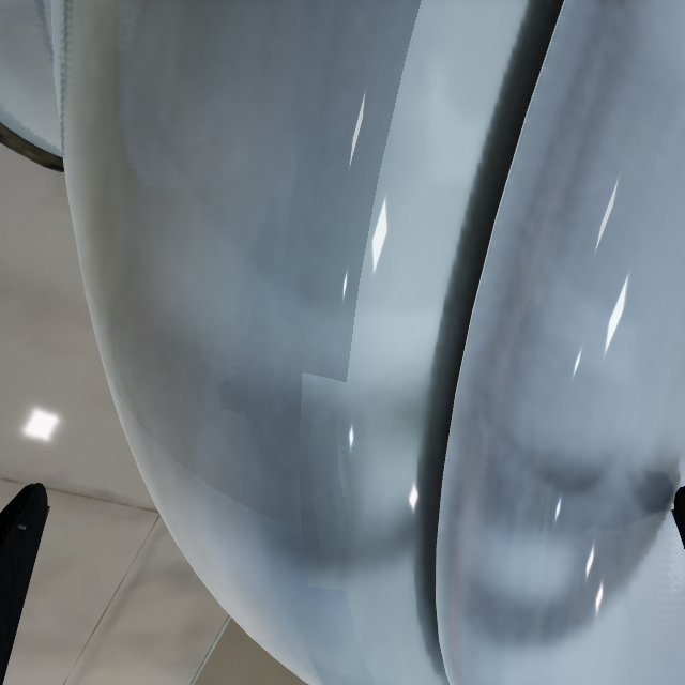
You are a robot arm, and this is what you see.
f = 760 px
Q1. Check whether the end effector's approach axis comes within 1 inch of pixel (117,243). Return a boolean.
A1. False

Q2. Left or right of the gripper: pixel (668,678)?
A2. Right.

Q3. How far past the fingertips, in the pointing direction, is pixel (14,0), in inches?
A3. 10.3 inches.

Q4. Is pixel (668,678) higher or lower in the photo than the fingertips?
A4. Lower.

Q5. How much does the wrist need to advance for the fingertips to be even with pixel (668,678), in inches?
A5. 0.4 inches.

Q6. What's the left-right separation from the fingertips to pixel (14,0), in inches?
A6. 5.9 inches left.

